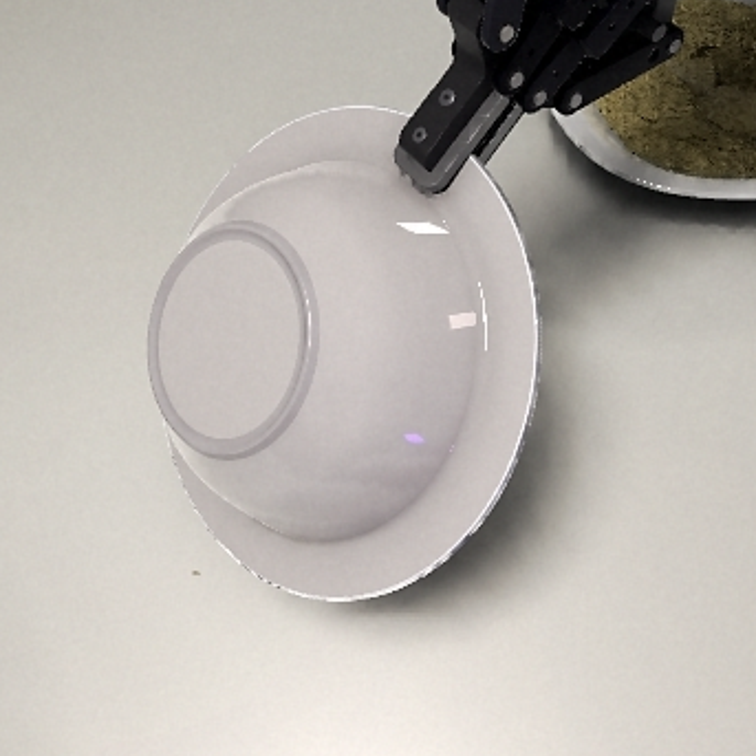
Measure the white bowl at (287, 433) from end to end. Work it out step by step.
Real size ≈ 12.4 cm
Endpoints: (183, 244), (515, 465)
Apparent size = √((515 - 183)² + (465 - 244)²) = 399 px
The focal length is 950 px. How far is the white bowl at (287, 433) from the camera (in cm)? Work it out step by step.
Depth = focal length · real size / apparent size = 950 · 12.4 / 399 = 29.5 cm
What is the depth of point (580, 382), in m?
0.449
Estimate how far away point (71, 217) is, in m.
0.491
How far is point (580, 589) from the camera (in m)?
0.393
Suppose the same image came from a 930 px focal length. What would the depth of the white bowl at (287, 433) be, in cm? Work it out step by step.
Depth = focal length · real size / apparent size = 930 · 12.4 / 399 = 28.9 cm
